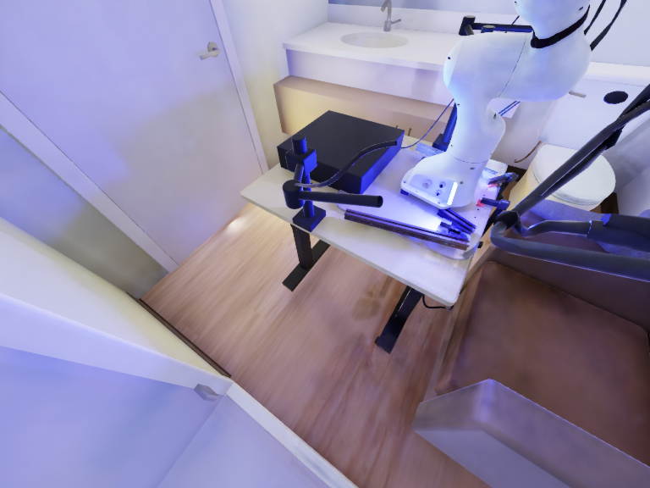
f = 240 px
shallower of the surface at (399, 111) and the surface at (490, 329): The surface at (490, 329).
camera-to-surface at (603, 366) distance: 72.5 cm.
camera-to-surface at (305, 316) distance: 133.9 cm.
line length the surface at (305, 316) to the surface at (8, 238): 111.5 cm.
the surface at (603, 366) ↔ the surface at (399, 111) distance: 134.7 cm.
